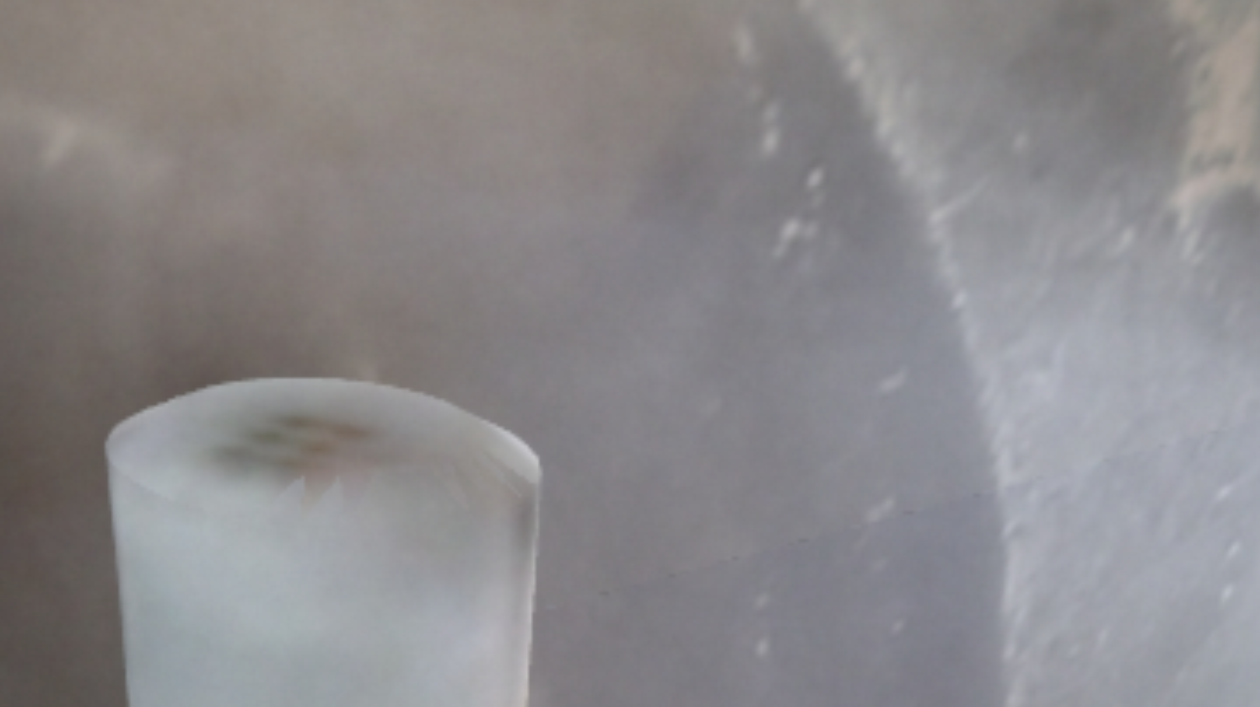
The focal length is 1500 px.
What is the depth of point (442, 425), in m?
0.092
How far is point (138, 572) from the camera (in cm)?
8.7
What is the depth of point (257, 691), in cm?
8.4
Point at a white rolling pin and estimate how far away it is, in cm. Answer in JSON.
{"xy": [323, 547], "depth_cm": 8.0}
